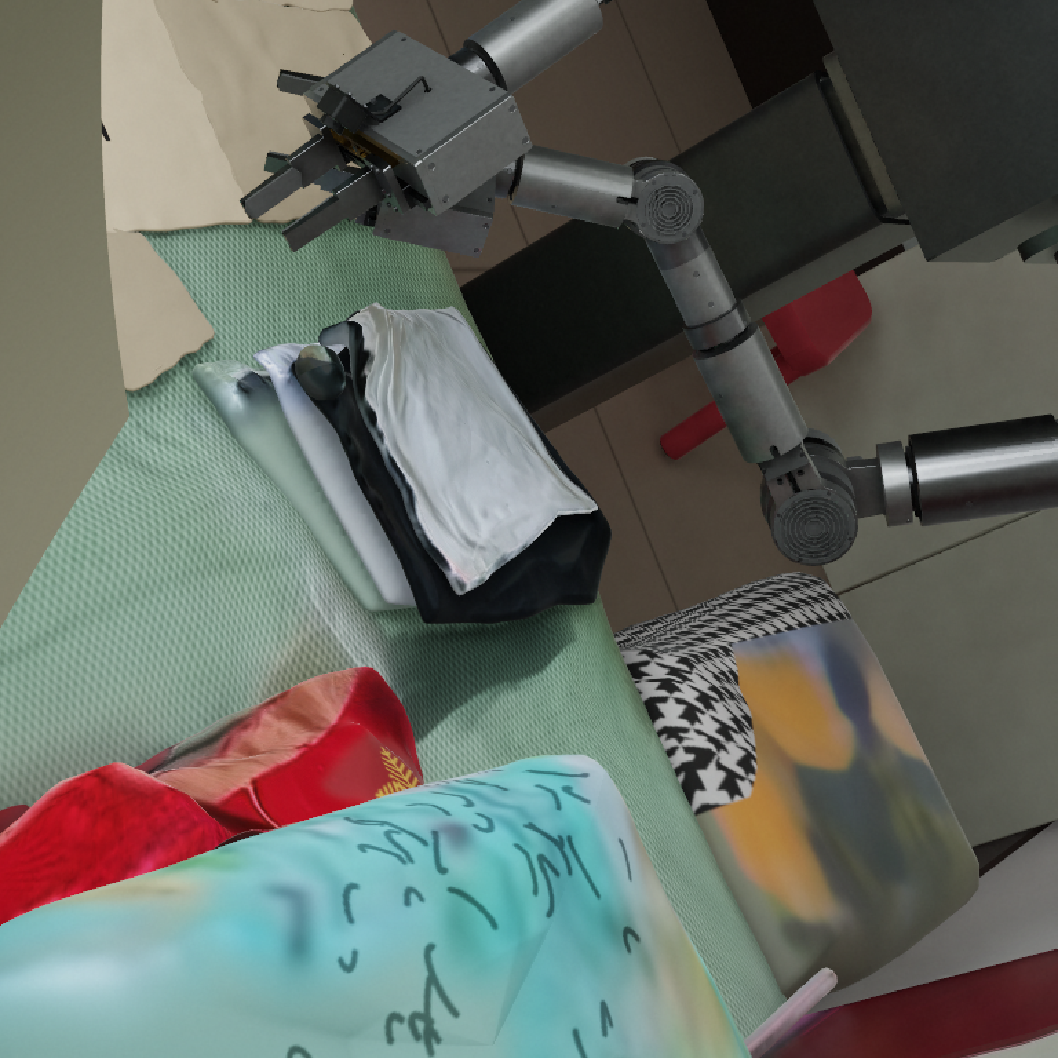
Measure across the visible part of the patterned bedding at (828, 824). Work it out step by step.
Real span ≈ 40.7 cm
Endpoints: (715, 596), (895, 958)
Apparent span = √((895 - 715)² + (958 - 596)²) = 404 px
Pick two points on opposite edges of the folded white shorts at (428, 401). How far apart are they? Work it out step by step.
Real span ≈ 22.8 cm
Endpoints: (367, 306), (524, 548)
Apparent span = √((524 - 367)² + (548 - 306)²) = 288 px
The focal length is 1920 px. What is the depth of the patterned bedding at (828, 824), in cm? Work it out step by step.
Distance = focal length · real span / apparent span = 1920 · 40.7 / 404 = 193.4 cm
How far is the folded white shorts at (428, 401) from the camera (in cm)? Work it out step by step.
Distance = focal length · real span / apparent span = 1920 · 22.8 / 288 = 152.0 cm
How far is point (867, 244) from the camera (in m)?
1.863
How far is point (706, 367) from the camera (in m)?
1.575
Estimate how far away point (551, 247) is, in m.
1.983
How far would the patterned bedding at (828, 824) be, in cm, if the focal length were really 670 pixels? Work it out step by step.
Distance = focal length · real span / apparent span = 670 · 40.7 / 404 = 67.5 cm
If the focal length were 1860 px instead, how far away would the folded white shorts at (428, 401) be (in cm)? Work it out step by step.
Distance = focal length · real span / apparent span = 1860 · 22.8 / 288 = 147.2 cm
